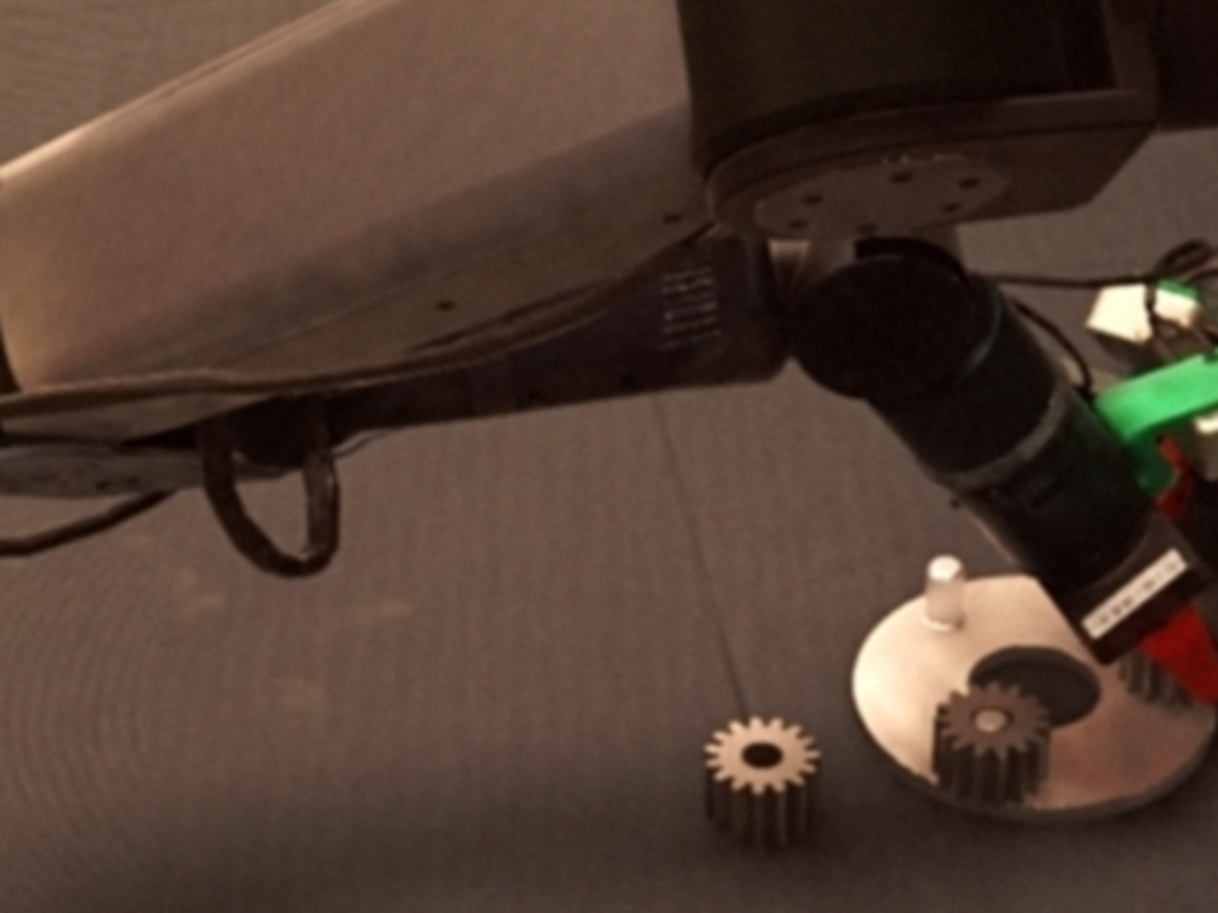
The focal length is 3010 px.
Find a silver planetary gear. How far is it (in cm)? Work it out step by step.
Position in the image: (985, 763)
Edges: (986, 798), (996, 682)
Size in pixels = sqrt((996 - 986)^2 + (798 - 682)^2) = 116 px
Physical size ≈ 4.4 cm
Depth = focal length * physical size / size in pixels = 3010 * 4.4 / 116 = 114.2 cm
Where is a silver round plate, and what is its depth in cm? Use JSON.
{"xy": [930, 648], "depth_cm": 117.3}
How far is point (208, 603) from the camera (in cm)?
122.6
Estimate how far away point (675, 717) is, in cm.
115.7
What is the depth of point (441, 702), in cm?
117.0
